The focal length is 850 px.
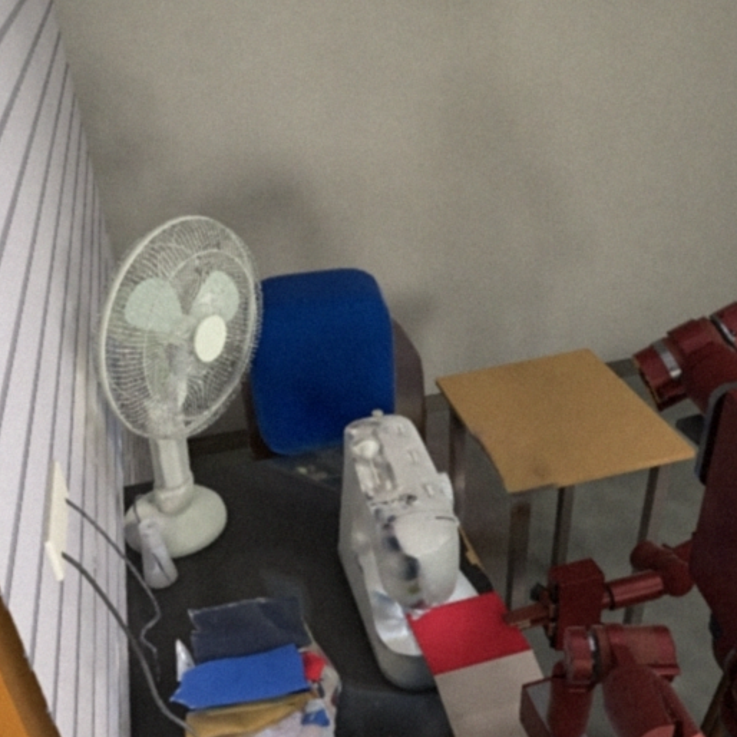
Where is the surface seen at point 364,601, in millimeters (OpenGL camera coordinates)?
(-6, -394, -1415)

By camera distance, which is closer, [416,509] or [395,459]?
[416,509]

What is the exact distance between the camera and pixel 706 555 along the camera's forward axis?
1.139m

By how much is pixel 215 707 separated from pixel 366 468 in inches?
17.11

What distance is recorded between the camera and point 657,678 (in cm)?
76.3

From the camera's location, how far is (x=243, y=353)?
161.8 centimetres

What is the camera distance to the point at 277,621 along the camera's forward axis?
4.147 ft

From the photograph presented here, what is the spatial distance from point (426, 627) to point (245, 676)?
0.987 feet

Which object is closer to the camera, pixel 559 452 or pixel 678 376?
pixel 678 376

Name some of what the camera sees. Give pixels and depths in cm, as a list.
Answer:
- white table fan (132, 308): 133.9 cm
- bright blue cloth (220, 690): 114.6 cm

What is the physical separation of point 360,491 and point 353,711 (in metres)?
0.343

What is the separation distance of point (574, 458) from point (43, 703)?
49.54 inches

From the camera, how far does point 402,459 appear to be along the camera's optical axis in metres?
1.357

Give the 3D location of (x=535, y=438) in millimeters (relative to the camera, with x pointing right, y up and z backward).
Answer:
(373, -158, -1923)

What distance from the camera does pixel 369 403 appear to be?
6.151 feet

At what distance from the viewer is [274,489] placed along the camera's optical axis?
177.3 cm

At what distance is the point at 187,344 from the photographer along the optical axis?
4.732ft
